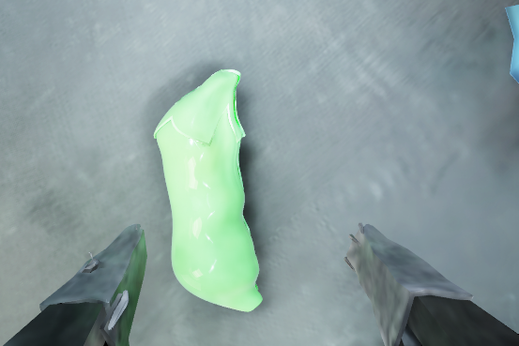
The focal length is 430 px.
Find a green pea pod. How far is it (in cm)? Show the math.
Position in the image: (214, 132)
Endpoints: (193, 91), (218, 304)
Apparent span = √((218 - 193)² + (304 - 91)²) = 214 px
Physical span ≈ 7.4 cm
Depth = focal length × physical span / apparent span = 430 × 7.4 / 214 = 14.9 cm
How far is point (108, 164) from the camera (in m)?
0.179
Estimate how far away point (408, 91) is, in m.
0.174
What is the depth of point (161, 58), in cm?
17.6
